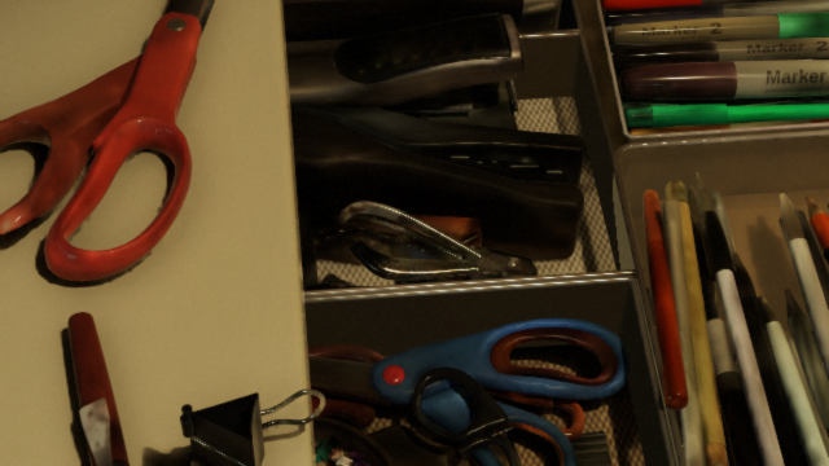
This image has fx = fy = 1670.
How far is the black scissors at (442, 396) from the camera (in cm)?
75.4
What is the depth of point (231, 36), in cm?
60.2
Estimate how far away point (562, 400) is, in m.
0.73
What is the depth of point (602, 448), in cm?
71.8
